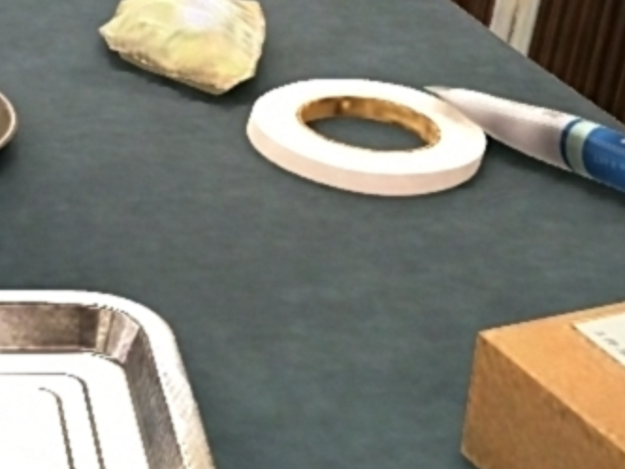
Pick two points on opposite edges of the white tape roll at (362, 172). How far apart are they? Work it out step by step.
Real size ≈ 12.6 cm
Opposite edges: (250, 117), (481, 155)
Size in pixels = √((481 - 250)² + (155 - 117)²) = 234 px
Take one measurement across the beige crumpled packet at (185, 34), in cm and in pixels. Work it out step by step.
Real size ≈ 9.2 cm
Opposite edges: (113, 17), (261, 53)
Size in pixels = √((261 - 113)² + (53 - 17)²) = 152 px
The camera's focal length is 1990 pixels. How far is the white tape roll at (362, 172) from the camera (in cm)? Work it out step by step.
Depth = focal length · real size / size in pixels = 1990 · 12.6 / 234 = 107.2 cm
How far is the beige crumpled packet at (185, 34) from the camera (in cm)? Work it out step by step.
Depth = focal length · real size / size in pixels = 1990 · 9.2 / 152 = 120.4 cm
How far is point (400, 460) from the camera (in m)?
0.811
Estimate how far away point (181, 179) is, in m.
1.018
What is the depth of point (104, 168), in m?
1.018
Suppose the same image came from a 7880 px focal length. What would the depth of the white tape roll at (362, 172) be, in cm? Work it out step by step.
Depth = focal length · real size / size in pixels = 7880 · 12.6 / 234 = 424.3 cm
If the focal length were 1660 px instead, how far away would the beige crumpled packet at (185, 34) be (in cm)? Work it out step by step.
Depth = focal length · real size / size in pixels = 1660 · 9.2 / 152 = 100.5 cm
